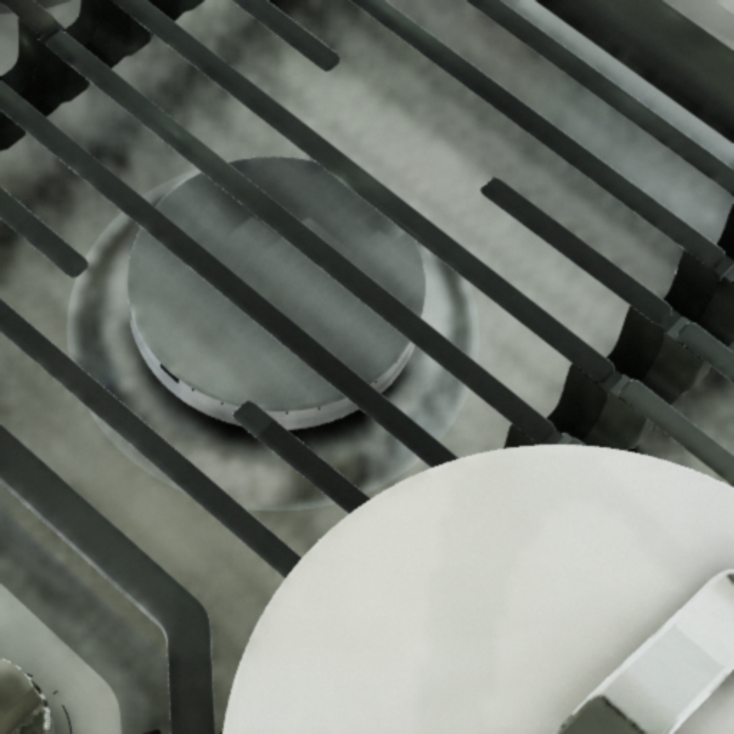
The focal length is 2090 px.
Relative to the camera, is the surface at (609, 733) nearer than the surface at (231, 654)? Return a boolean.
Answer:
true
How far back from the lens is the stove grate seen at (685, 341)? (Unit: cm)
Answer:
79.1 centimetres
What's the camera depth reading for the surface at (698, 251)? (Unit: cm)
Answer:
81.2 centimetres
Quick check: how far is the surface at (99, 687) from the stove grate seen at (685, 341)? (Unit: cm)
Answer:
25.3 centimetres
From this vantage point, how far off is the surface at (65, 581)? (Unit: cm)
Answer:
78.8 centimetres
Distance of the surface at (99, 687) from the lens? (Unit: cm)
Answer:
73.5 centimetres
